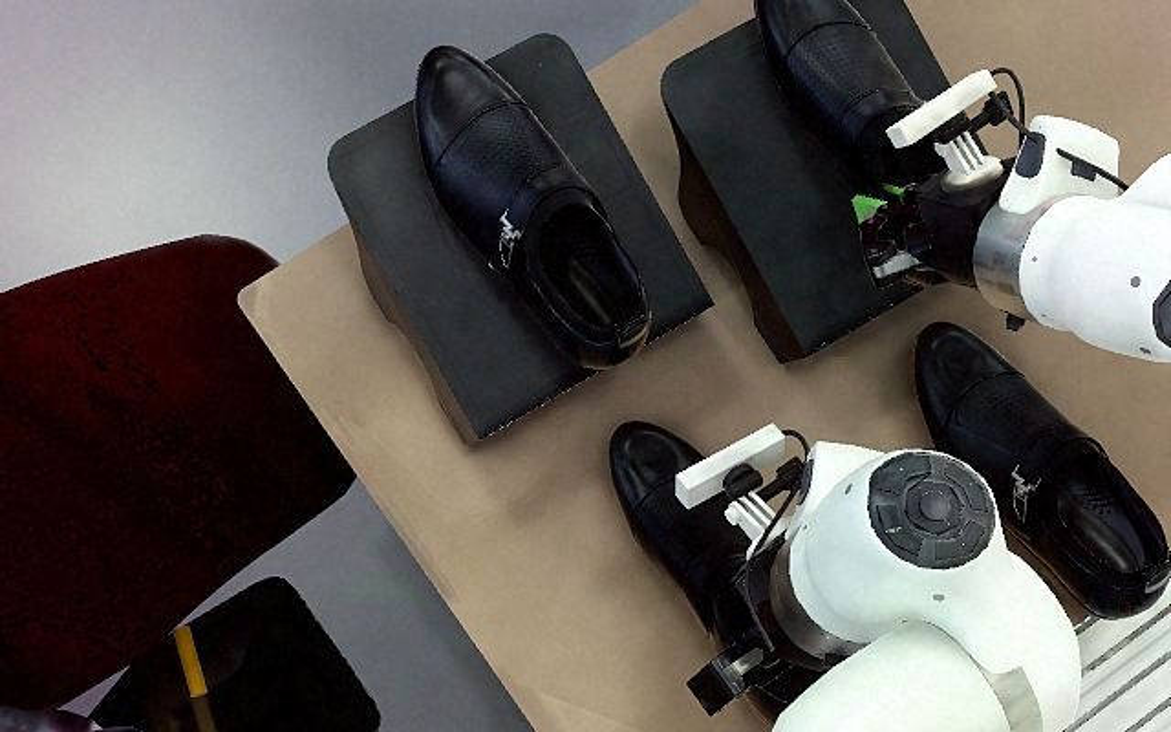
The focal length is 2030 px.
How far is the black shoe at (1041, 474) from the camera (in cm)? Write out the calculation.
Real size ≈ 27.7 cm
Opposite edges: (918, 332), (1154, 604)
Size in pixels = √((1154 - 918)² + (604 - 332)²) = 360 px
Distance = focal length · real size / size in pixels = 2030 · 27.7 / 360 = 156.2 cm
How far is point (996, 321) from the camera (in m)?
1.653
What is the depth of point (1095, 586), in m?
1.523
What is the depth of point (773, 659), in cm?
127.1
